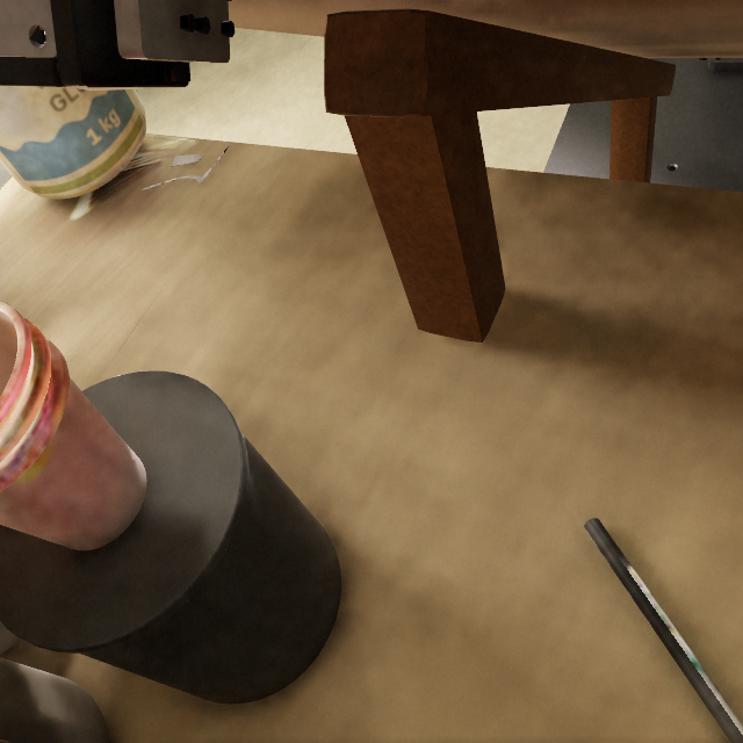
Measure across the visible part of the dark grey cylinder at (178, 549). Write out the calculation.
Actual span ≈ 7.3 cm
Opposite edges: (94, 659), (256, 450)
Span in the image = √((256 - 94)² + (659 - 450)²) = 264 px
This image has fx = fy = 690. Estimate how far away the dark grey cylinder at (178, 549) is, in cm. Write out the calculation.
Distance = focal length · actual span / span in the image = 690 · 7.3 / 264 = 19.1 cm
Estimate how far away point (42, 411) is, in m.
0.155
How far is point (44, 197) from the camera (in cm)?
49.3
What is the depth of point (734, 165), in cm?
85.6
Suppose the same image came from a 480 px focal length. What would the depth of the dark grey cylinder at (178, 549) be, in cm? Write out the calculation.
Distance = focal length · actual span / span in the image = 480 · 7.3 / 264 = 13.3 cm
